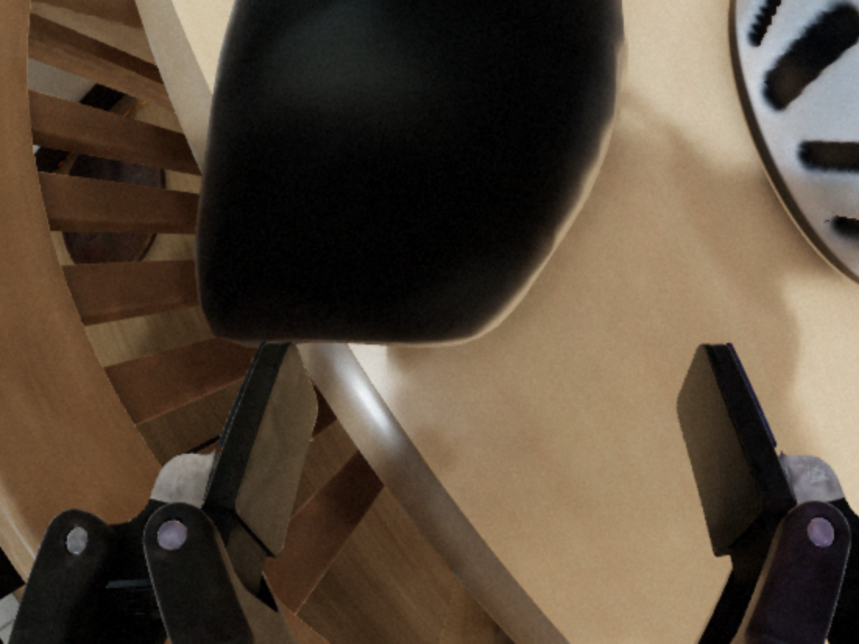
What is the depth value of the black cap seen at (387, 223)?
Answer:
99 millimeters
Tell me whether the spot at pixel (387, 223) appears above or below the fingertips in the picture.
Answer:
Above
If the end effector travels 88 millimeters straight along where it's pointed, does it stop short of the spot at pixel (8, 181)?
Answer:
No
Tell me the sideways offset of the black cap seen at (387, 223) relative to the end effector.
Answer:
Left by 22 millimeters
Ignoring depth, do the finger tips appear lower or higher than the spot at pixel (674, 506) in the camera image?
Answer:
Higher
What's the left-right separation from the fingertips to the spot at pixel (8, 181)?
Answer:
Left by 185 millimeters
